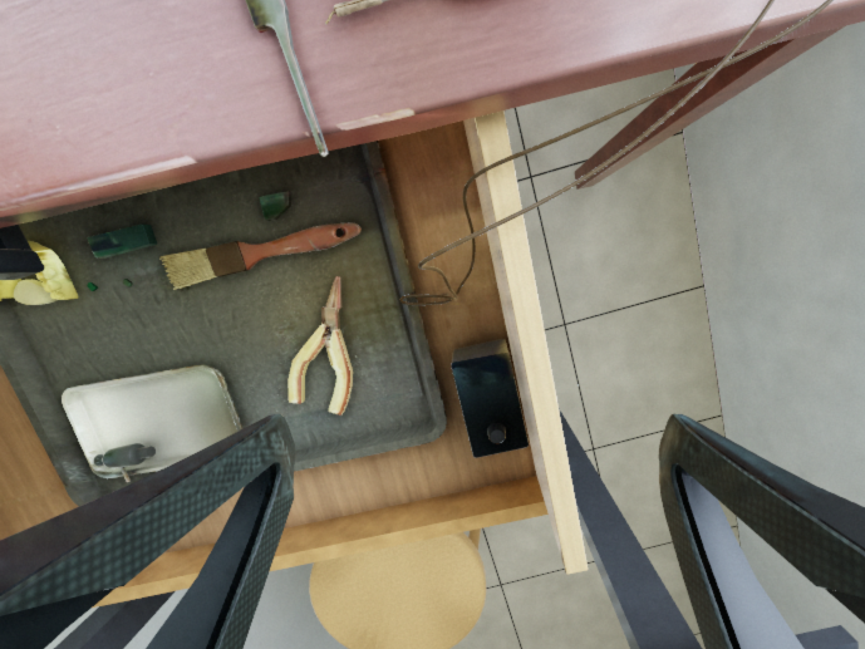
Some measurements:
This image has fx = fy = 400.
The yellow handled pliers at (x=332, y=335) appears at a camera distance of 35.9 cm.
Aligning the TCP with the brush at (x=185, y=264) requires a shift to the left.
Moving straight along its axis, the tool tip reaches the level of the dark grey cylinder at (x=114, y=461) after 18.2 cm.
